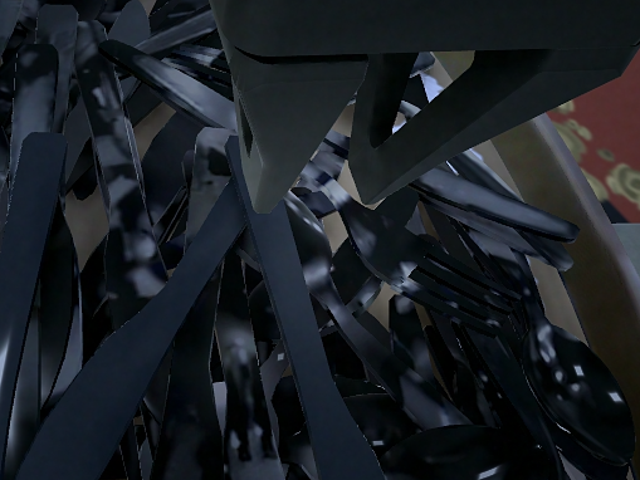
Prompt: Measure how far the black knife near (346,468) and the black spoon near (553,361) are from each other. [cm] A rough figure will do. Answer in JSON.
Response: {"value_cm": 11}

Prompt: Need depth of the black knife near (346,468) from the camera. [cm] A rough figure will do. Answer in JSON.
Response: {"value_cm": 21}

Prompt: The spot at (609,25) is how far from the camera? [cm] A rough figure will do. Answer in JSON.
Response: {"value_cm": 14}

